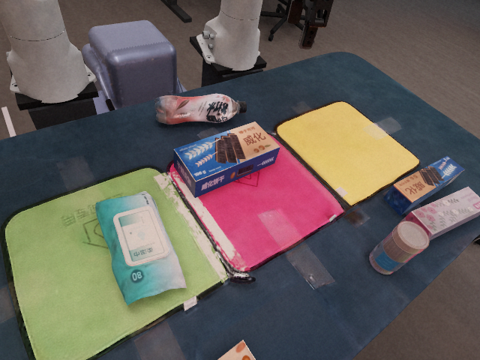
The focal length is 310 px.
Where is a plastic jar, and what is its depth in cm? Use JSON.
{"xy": [391, 256], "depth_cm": 53.0}
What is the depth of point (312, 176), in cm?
70.2
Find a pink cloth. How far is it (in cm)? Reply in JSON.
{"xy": [245, 230], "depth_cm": 58.7}
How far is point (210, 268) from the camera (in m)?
0.53
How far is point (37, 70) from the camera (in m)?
0.67
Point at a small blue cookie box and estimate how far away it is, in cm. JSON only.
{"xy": [413, 184], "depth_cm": 66.3}
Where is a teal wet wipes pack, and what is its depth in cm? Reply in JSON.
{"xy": [147, 274], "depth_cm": 46.7}
